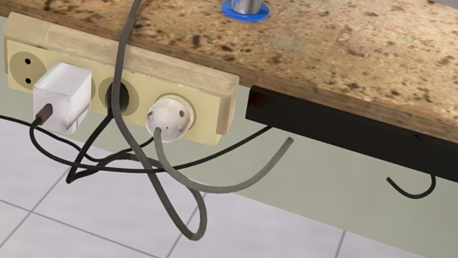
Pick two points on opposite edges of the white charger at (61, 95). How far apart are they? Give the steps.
True span: about 5.6 cm
Edges: (52, 130), (70, 63)
Span in pixels = sqrt((70 - 52)^2 + (130 - 63)^2) = 69 px
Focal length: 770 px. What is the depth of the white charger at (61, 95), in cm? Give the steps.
Depth = focal length * true span / span in pixels = 770 * 5.6 / 69 = 62.5 cm
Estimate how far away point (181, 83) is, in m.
0.591
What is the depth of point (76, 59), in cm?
61.8
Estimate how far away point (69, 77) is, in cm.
60.3
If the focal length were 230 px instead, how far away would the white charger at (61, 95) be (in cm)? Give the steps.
Depth = focal length * true span / span in pixels = 230 * 5.6 / 69 = 18.7 cm
